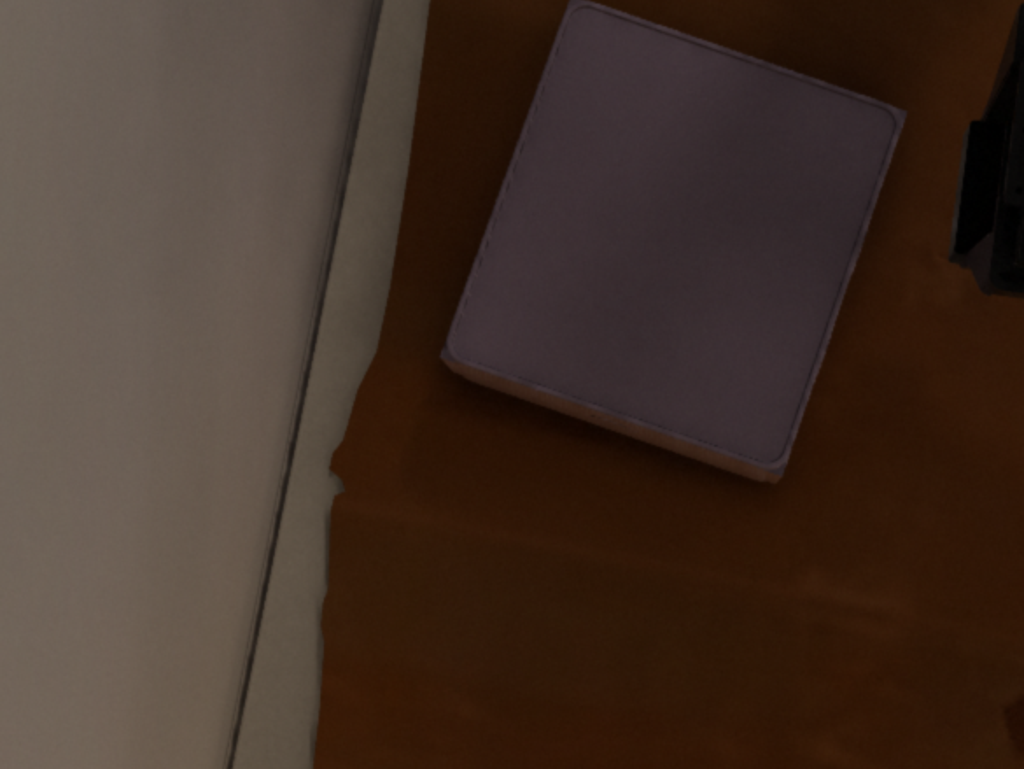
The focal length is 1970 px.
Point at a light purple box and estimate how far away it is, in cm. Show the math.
Position in the image: (590, 286)
Edge pixels: (606, 429), (737, 52)
Size in the image = √((737 - 606)² + (429 - 52)²) = 399 px
Actual size ≈ 15.7 cm
Depth = focal length · actual size / size in the image = 1970 · 15.7 / 399 = 77.5 cm
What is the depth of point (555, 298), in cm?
76.5
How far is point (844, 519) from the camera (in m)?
0.81
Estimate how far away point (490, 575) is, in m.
0.81
